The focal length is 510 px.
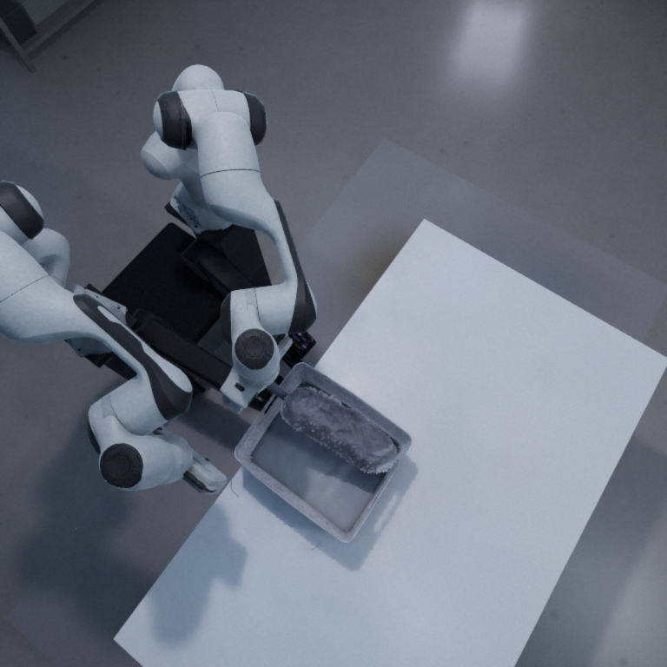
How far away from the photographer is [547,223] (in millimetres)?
2380

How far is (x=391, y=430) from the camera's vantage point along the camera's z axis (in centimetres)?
125.5

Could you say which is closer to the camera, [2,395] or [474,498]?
[474,498]

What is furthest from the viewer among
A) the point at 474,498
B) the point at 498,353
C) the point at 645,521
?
the point at 645,521

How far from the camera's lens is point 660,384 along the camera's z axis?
2106 millimetres

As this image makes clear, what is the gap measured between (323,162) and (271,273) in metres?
0.651

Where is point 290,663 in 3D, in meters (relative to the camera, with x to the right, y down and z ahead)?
(-0.097, 0.740, 1.142)

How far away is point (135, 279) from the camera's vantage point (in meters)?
1.826

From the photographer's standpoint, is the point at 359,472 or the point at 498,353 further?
the point at 498,353

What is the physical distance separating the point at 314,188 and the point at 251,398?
5.541 feet

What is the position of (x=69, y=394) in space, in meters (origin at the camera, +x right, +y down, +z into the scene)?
(-1.114, 0.259, 2.150)

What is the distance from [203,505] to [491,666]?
121.3 cm

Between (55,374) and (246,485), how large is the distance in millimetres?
1346

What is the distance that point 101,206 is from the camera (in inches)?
97.29

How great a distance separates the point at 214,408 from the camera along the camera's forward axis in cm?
211.5

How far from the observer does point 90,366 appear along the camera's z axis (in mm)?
2190

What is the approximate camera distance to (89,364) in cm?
219.4
